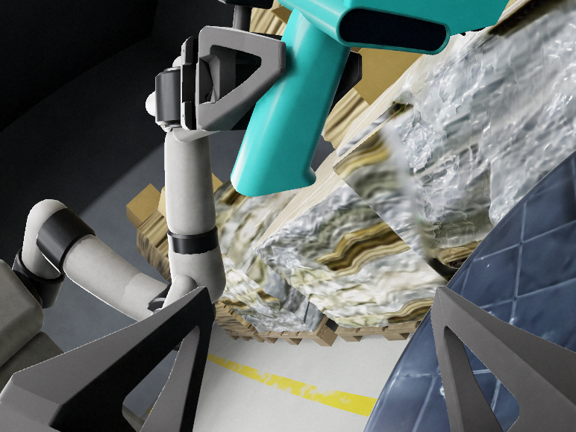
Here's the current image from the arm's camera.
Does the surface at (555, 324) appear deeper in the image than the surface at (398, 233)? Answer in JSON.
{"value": false}
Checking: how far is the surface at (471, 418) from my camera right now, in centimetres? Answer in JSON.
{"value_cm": 7.9}
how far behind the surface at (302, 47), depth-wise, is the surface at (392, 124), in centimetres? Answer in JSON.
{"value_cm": 54.7}
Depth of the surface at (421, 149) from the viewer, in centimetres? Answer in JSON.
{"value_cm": 67.8}
